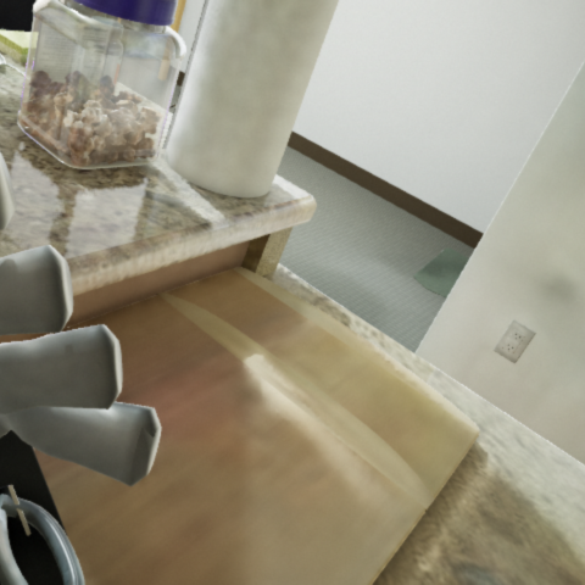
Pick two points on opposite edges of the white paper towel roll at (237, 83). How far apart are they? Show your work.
Actual size: about 13.7 cm
Opposite edges: (186, 66), (300, 104)
Size in the image = sqrt((300 - 186)^2 + (104 - 66)^2) = 120 px
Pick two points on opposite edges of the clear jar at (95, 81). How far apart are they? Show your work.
Actual size: about 14.5 cm
Opposite edges: (73, 166), (113, 16)
Size in the image = sqrt((113 - 73)^2 + (166 - 16)^2) = 155 px
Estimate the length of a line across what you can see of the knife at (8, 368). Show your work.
Actual size: about 1.9 cm
Opposite edges: (4, 343), (17, 410)
Size in the image = sqrt((17 - 4)^2 + (410 - 343)^2) = 68 px
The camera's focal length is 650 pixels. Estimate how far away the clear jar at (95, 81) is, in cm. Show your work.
Depth = focal length * actual size / size in the image = 650 * 14.5 / 155 = 60.8 cm
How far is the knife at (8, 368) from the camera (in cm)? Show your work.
Depth = focal length * actual size / size in the image = 650 * 1.9 / 68 = 18.2 cm
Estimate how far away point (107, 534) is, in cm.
42.9
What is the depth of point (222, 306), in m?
0.705
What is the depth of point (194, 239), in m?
0.625
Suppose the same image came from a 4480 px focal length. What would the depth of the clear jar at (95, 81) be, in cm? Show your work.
Depth = focal length * actual size / size in the image = 4480 * 14.5 / 155 = 419.1 cm
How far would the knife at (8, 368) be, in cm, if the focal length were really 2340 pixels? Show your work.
Depth = focal length * actual size / size in the image = 2340 * 1.9 / 68 = 65.4 cm
